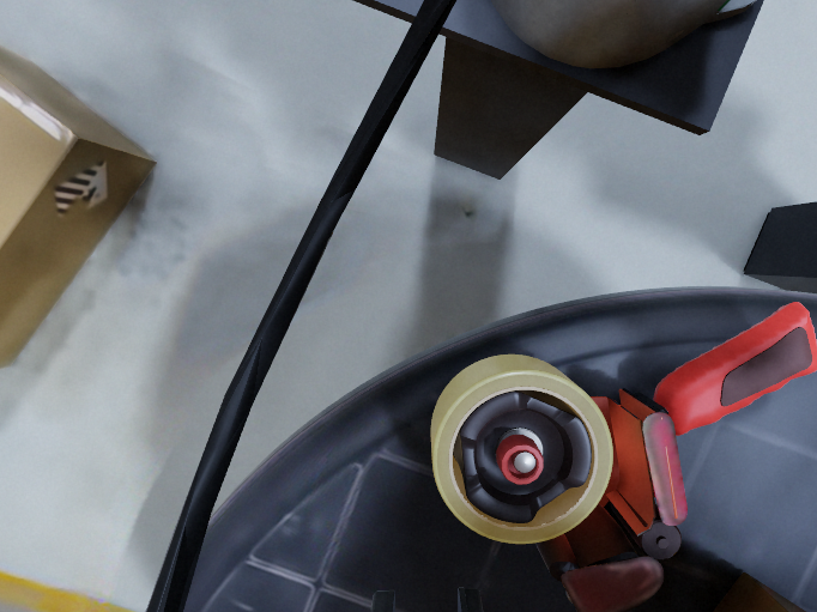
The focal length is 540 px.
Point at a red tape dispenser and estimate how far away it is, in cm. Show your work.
Pixel: (598, 594)
Opposite edges: (561, 581), (740, 333)
Span in the image = √((740 - 561)² + (581 - 333)²) = 306 px
Actual span ≈ 17.4 cm
Depth = focal length × actual span / span in the image = 540 × 17.4 / 306 = 30.7 cm
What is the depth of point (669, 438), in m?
0.29
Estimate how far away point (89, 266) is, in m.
1.03
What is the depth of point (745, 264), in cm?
103.3
